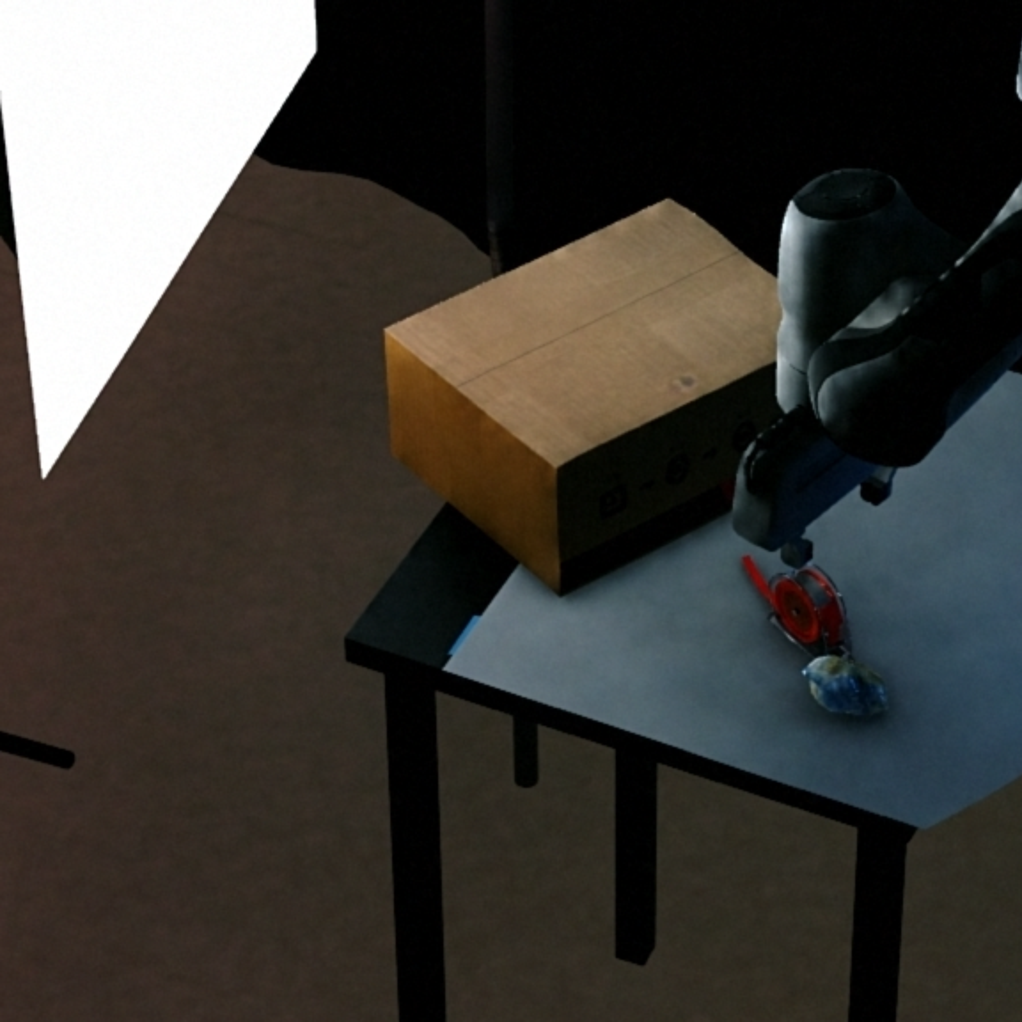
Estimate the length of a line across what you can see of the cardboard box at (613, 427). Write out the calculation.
True size ≈ 25.6 cm
Edge pixels: (535, 259), (667, 544)
Size in pixels = √((667 − 535)² + (544 − 259)²) = 314 px
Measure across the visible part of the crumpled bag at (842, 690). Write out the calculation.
True size ≈ 3.8 cm
Edge pixels: (840, 711), (847, 660)
Size in pixels = √((847 − 840)² + (711 − 660)²) = 51 px
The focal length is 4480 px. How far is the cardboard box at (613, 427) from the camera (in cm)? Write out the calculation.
Distance = focal length × true size ÷ size in pixels = 4480 × 25.6 ÷ 314 = 365.2 cm
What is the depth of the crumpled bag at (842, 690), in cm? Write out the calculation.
Distance = focal length × true size ÷ size in pixels = 4480 × 3.8 ÷ 51 = 333.8 cm
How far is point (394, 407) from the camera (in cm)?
348.8
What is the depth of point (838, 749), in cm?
327.2
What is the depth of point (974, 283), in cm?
284.9
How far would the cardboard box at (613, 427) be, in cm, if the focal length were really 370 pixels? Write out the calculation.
Distance = focal length × true size ÷ size in pixels = 370 × 25.6 ÷ 314 = 30.2 cm
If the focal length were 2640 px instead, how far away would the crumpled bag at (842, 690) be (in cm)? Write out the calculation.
Distance = focal length × true size ÷ size in pixels = 2640 × 3.8 ÷ 51 = 196.7 cm
